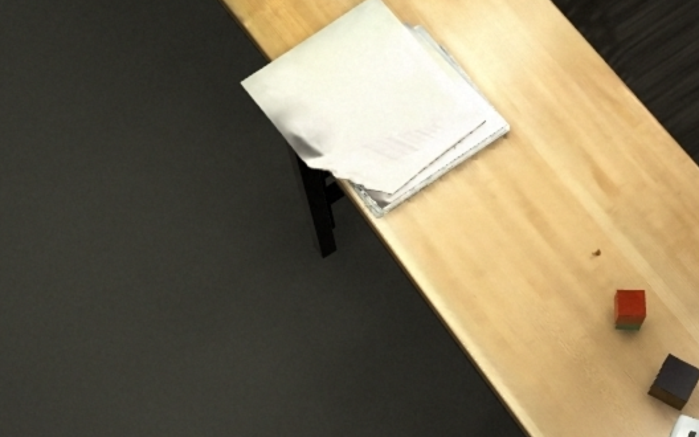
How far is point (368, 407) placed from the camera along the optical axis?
3337 mm

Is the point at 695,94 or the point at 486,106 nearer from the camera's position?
the point at 486,106

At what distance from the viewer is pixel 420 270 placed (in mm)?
2403

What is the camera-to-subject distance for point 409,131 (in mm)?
2477

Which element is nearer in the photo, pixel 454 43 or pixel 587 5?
pixel 454 43

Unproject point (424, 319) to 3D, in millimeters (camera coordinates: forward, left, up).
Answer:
(3418, -206, -278)

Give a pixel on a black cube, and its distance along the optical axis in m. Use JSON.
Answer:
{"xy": [671, 374], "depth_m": 2.222}

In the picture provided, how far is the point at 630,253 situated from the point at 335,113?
25.40 inches

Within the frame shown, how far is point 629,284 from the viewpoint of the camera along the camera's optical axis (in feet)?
7.75

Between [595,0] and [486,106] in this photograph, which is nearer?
[486,106]

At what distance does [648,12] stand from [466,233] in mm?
1608

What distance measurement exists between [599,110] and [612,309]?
1.382 ft

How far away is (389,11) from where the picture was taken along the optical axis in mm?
2587

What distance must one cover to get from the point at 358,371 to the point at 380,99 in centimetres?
108.8

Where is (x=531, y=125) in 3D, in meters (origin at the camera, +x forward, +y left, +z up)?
(2.505, -0.368, 0.189)

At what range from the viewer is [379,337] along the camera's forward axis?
341.0cm

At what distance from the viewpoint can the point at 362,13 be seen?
2.59m

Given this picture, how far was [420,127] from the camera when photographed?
2.48 meters
